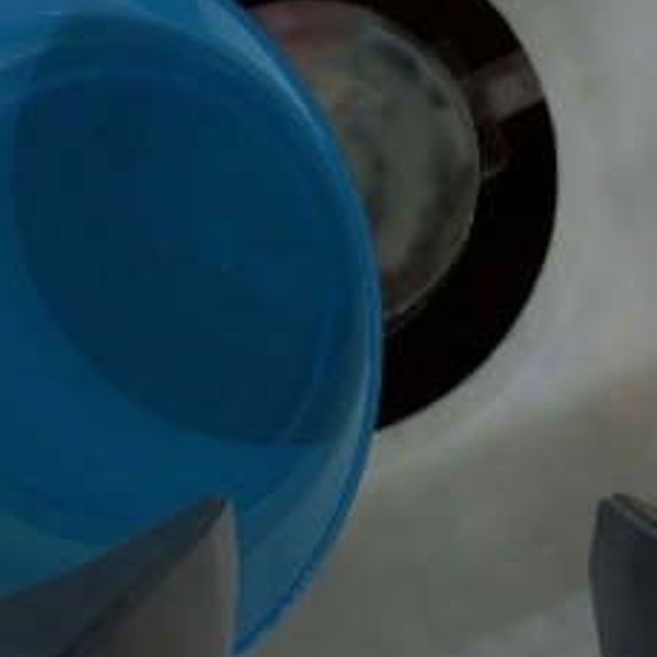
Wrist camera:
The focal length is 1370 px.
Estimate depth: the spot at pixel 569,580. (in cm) about 25.1 cm
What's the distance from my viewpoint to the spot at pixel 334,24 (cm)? about 24.4 cm
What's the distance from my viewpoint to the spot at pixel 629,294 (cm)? about 25.7 cm
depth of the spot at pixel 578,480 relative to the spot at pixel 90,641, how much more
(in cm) about 17.8 cm
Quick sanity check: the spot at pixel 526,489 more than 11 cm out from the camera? yes
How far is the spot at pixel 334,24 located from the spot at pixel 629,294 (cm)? about 7.5 cm
